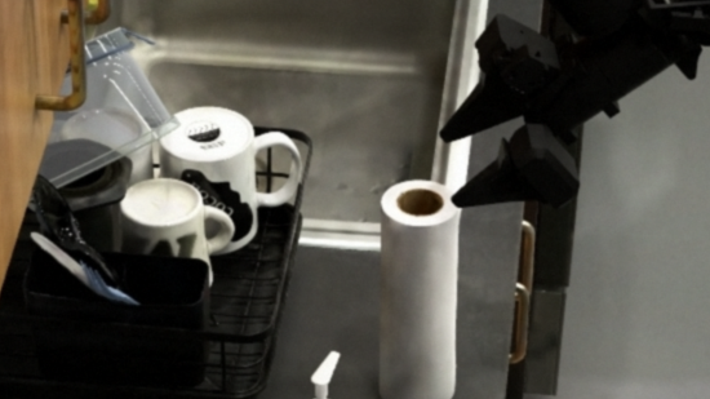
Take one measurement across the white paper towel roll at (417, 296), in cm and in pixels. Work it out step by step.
Actual size: about 6.5 cm
Edge pixels: (381, 296), (456, 297)
Apparent size = sqrt((456 - 381)^2 + (297 - 296)^2) = 75 px
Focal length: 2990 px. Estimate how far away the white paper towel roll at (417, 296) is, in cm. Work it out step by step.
Depth = focal length * actual size / apparent size = 2990 * 6.5 / 75 = 259.1 cm
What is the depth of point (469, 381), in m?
2.639
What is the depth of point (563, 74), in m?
2.331
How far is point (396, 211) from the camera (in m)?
2.493
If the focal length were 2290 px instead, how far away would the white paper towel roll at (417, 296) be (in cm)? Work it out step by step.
Depth = focal length * actual size / apparent size = 2290 * 6.5 / 75 = 198.5 cm
